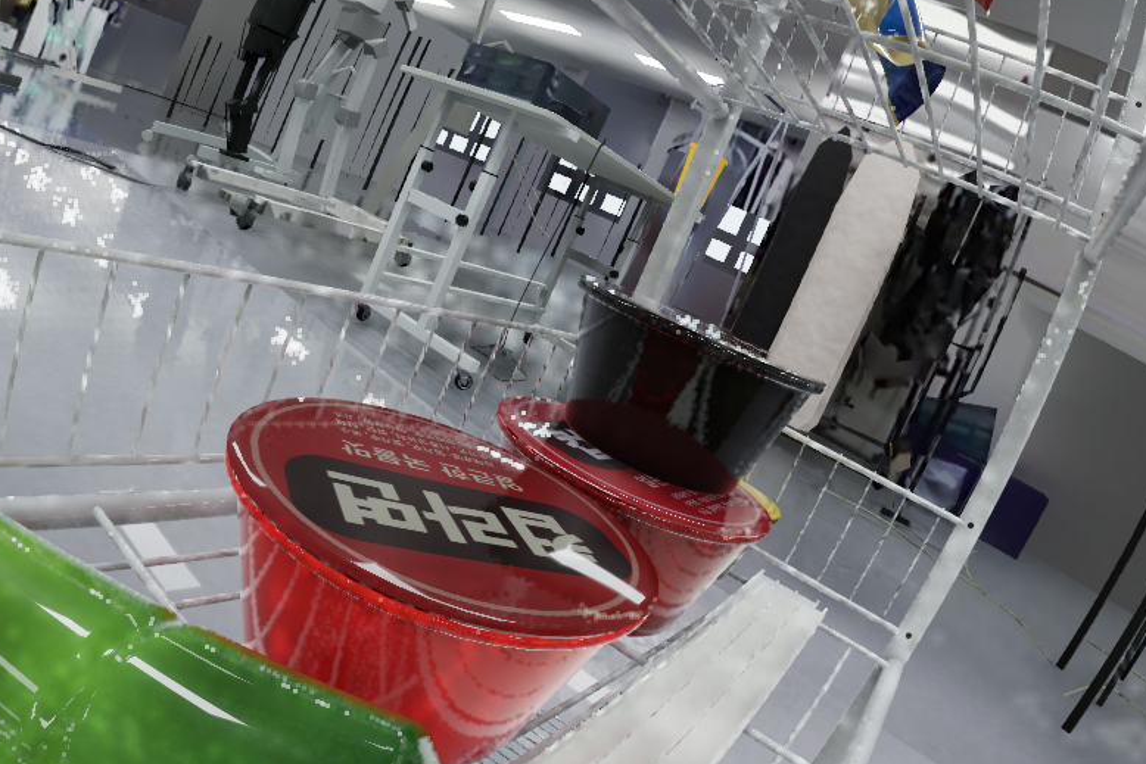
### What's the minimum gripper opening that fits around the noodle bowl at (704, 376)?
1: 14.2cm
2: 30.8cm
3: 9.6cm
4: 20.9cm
3

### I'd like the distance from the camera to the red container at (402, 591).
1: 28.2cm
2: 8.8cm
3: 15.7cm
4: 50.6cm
3

